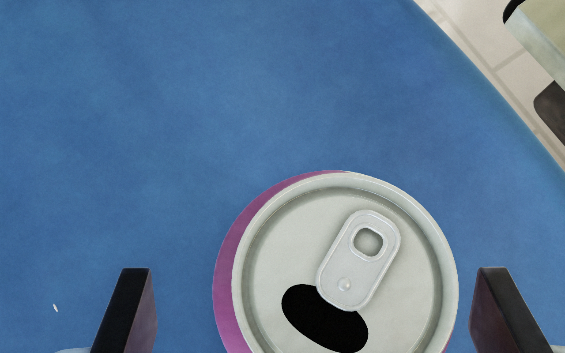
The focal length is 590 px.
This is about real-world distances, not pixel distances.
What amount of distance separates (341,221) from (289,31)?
0.161 meters

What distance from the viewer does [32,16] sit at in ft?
0.908

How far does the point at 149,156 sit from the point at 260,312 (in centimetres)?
14.3

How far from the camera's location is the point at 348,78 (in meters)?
0.277

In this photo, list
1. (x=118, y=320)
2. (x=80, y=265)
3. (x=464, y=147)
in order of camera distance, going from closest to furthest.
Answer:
(x=118, y=320) < (x=80, y=265) < (x=464, y=147)

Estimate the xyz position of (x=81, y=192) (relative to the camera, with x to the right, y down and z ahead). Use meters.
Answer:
(-0.087, 0.007, 0.256)

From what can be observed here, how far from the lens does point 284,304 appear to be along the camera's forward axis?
0.448 feet

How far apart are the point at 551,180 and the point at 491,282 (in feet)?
0.479

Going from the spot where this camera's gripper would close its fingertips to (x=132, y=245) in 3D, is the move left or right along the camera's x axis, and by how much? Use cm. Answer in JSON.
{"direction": "left", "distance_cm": 7.2}

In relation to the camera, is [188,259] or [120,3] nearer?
[188,259]

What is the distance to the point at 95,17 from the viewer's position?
10.95 inches

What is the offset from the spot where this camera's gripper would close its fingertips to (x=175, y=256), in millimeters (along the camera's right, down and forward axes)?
(-54, 8, 83)

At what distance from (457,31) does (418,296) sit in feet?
4.055

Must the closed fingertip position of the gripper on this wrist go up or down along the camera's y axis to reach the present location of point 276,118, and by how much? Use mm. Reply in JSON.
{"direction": "up", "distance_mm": 52}

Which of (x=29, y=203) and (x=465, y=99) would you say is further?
(x=465, y=99)

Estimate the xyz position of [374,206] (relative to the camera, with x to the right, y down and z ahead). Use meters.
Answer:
(0.023, 0.007, 0.144)

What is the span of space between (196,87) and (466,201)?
0.435 feet

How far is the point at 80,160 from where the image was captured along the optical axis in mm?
260

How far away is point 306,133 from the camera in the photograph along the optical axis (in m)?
0.268

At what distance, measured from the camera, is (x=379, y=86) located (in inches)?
10.89

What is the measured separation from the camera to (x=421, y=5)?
129.0 centimetres

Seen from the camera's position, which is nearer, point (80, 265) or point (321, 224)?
point (321, 224)

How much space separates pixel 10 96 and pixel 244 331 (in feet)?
0.624

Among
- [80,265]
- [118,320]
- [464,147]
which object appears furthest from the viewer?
[464,147]

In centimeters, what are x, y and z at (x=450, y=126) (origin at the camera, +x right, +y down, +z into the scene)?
(7.8, -2.3, 27.4)

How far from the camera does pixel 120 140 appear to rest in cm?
26.3

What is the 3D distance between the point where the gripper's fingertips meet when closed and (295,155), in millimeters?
103
